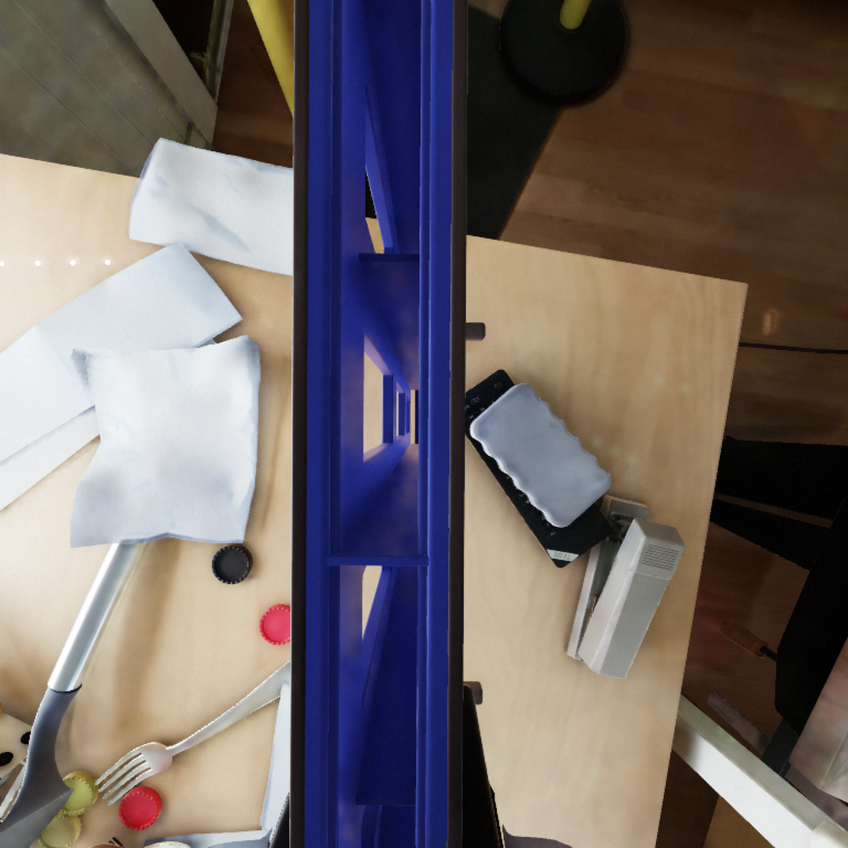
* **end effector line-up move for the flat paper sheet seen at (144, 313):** 0.220 m left, then 0.151 m up
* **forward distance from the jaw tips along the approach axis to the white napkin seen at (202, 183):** 0.238 m
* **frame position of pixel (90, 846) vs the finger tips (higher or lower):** lower
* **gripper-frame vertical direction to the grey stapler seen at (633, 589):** down
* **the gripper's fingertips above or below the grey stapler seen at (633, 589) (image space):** below
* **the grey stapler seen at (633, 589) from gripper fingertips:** 0.262 m
